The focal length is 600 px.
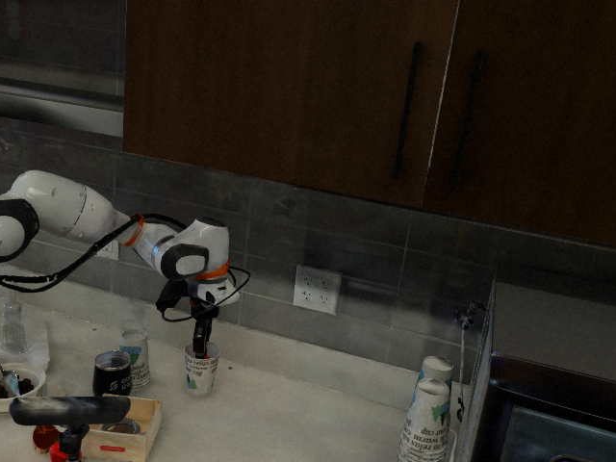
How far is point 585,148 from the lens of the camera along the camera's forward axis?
935 mm

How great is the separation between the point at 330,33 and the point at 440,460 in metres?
0.803

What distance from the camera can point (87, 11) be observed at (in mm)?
1530

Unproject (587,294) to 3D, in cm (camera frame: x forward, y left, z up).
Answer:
(117.6, -54.7, -12.3)

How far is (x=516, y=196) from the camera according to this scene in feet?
3.232

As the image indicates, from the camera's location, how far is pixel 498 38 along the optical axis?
3.063 feet

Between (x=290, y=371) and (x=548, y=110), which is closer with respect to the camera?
(x=548, y=110)

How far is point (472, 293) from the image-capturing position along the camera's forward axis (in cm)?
140.7

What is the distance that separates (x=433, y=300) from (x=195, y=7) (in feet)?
2.770

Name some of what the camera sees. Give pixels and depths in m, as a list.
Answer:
- white bowl (0, 403): 1.287 m
- clear bottle (12, 331): 1.526 m

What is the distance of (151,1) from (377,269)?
0.780m

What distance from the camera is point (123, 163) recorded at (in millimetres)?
1610

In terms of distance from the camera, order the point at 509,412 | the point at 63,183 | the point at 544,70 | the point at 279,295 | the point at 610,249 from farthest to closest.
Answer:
the point at 279,295 > the point at 63,183 > the point at 610,249 > the point at 544,70 > the point at 509,412

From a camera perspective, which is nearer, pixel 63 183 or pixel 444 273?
pixel 63 183

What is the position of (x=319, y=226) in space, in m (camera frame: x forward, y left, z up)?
(1.483, -0.027, 0.011)

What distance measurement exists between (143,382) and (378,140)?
2.843 feet

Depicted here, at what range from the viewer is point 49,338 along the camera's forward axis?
1.650m

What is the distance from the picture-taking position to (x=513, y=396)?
2.636ft
